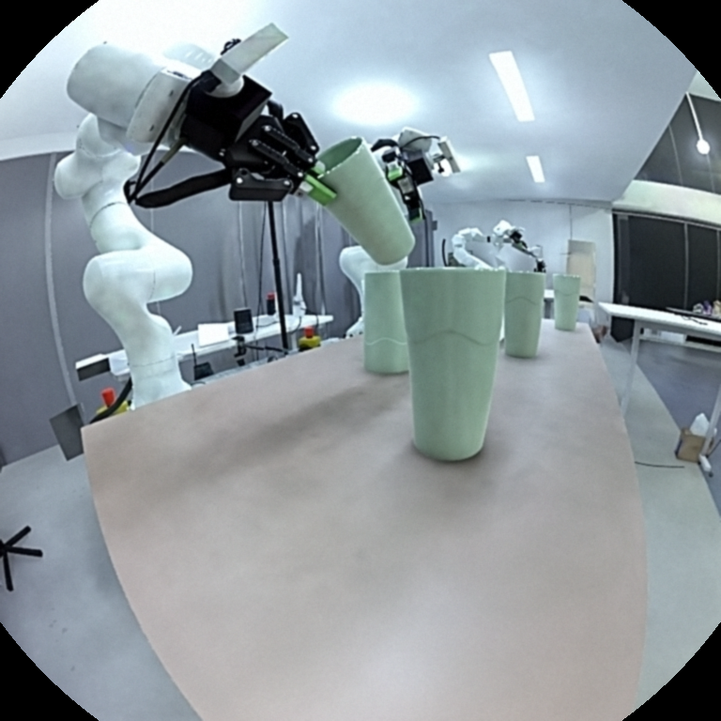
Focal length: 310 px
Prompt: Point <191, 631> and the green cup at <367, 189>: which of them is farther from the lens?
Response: the green cup at <367, 189>

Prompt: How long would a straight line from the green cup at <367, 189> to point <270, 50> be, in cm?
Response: roughly 18.0 cm

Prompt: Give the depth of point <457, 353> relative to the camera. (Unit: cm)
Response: roughly 21.5 cm

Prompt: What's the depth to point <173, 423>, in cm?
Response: roughly 33.8 cm

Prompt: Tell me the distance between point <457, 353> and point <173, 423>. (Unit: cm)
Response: roughly 34.5 cm

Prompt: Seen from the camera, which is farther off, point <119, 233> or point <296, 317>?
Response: point <296, 317>

